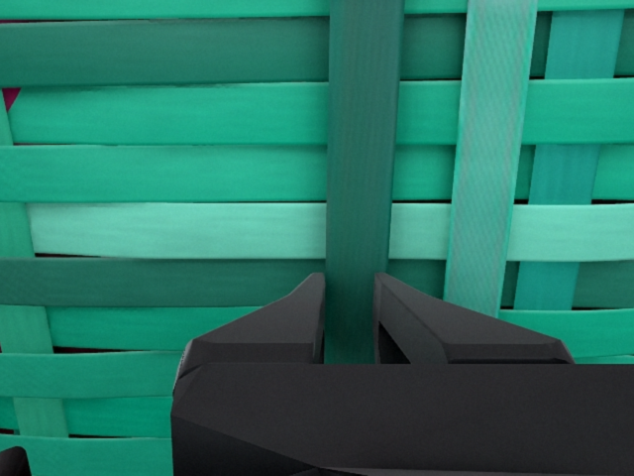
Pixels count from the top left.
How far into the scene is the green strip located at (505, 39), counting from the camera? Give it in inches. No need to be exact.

Maybe 6 inches.

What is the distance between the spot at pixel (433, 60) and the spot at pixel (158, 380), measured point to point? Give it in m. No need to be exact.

They're about 0.12 meters apart.

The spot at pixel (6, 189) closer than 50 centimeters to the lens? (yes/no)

yes

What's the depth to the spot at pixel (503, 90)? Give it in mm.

170 millimeters or so.

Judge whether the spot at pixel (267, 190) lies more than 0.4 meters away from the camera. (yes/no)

no

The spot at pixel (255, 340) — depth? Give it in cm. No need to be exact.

Looks like 11 centimeters.

